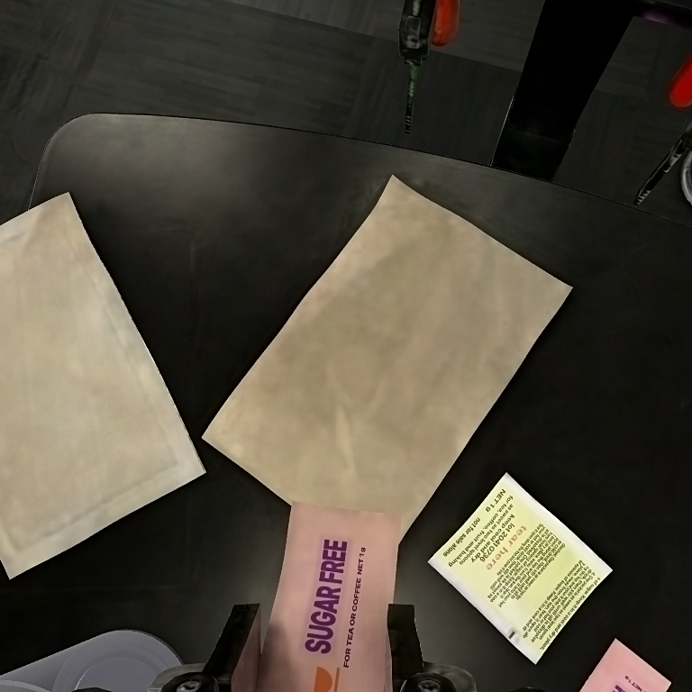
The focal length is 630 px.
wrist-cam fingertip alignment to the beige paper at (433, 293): right 4.5 cm; up 9.9 cm
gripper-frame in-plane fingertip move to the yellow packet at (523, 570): right 8.4 cm; down 2.9 cm
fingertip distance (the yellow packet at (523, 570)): 14.4 cm
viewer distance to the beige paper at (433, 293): 31.5 cm
